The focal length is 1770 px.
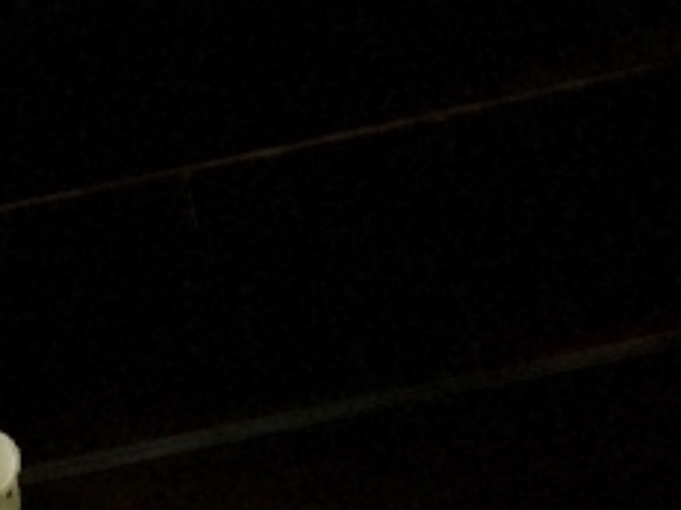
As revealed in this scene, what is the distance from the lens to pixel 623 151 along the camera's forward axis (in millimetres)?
1013

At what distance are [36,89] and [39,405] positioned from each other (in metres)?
0.180

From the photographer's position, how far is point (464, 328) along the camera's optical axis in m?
0.907

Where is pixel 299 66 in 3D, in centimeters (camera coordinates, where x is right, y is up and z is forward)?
(-2.2, 9.7, 92.1)

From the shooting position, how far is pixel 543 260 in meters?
0.971

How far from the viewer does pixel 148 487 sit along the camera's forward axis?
0.820 metres

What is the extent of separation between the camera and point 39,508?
2.681ft

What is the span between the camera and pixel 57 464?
2.769 feet

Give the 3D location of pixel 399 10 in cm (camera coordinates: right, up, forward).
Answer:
(3.1, 13.3, 98.0)

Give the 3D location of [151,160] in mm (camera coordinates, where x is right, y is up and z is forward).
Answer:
(-88, 44, 830)

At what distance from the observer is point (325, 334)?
0.929 m

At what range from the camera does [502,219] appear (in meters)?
1.030

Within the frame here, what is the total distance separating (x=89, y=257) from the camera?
42.28 inches
